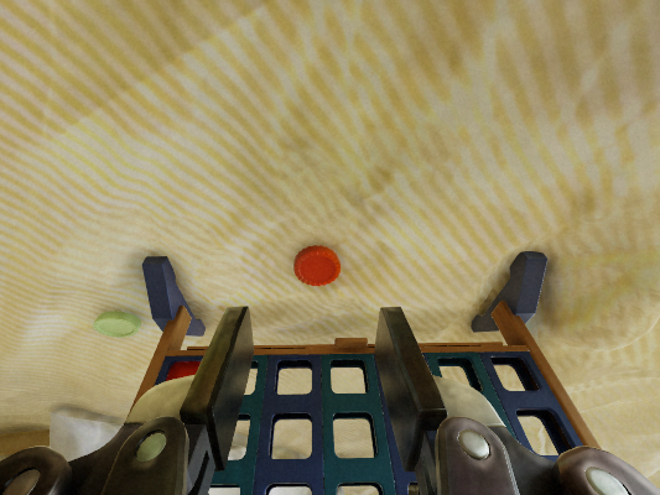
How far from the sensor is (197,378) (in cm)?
6.6

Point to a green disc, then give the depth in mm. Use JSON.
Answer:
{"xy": [113, 318], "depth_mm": 205}

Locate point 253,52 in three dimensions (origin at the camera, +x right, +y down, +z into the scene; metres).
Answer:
(-0.030, -0.075, 0.107)

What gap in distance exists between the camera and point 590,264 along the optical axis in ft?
0.59

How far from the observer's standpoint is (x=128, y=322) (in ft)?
0.69

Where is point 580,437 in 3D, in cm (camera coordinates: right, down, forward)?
(13.4, 10.3, 15.9)

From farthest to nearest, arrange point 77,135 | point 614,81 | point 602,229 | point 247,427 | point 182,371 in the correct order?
point 247,427 → point 182,371 → point 602,229 → point 77,135 → point 614,81

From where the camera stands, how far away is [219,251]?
0.609 feet

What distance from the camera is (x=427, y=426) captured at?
0.06m

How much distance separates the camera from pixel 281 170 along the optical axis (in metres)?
0.15

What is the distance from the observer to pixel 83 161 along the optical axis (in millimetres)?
131

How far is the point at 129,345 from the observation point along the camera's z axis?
24.9cm

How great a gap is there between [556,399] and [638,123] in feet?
0.50

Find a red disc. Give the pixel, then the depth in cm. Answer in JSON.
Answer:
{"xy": [311, 262], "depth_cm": 18.9}

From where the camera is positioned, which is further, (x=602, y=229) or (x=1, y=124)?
(x=602, y=229)

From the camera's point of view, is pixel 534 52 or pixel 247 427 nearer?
pixel 534 52

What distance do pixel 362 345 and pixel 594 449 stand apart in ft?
0.47

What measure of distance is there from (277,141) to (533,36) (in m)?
0.10

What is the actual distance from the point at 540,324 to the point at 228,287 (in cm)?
24.4
